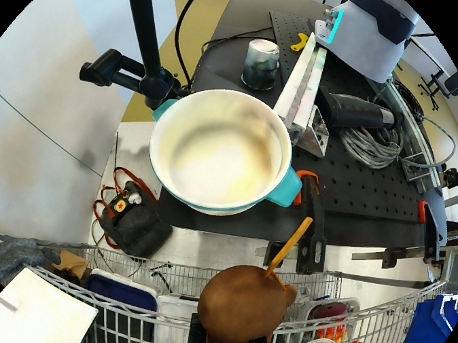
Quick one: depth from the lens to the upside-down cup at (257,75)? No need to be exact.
About 22 cm

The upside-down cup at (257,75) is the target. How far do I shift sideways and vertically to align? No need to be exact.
Right: 5 cm, then up: 21 cm

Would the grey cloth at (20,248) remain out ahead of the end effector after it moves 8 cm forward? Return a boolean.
True

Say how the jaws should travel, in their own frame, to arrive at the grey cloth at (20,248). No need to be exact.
Left: 42 cm, then down: 7 cm, then forward: 13 cm

